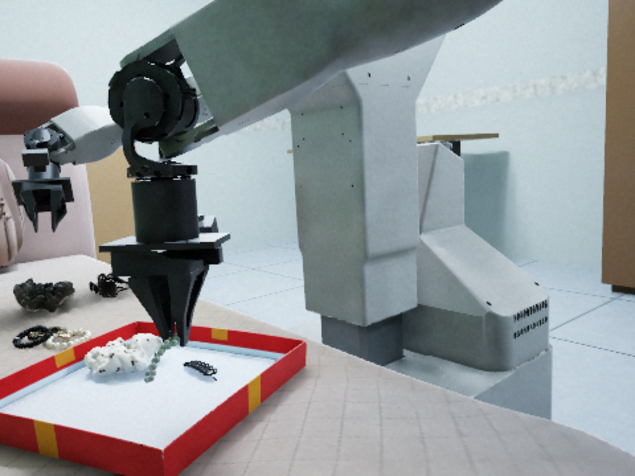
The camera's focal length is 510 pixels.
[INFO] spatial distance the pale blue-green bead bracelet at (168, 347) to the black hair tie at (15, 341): 46 cm.
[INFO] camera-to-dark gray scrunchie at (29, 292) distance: 93 cm.
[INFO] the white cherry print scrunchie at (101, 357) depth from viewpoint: 59 cm.
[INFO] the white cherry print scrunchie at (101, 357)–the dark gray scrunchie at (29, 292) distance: 44 cm.
